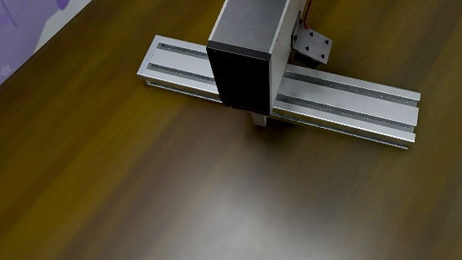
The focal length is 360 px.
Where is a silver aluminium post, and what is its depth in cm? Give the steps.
Position in the image: (374, 117)
Edges: (339, 135), (354, 78)
Size in the image = √((354 - 339)² + (135 - 78)²) = 59 px
Real size ≈ 6.4 cm
Depth = focal length · real size / size in the image = 360 · 6.4 / 59 = 39.1 cm
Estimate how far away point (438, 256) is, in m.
0.346
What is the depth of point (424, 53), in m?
0.442
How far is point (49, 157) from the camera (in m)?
0.420
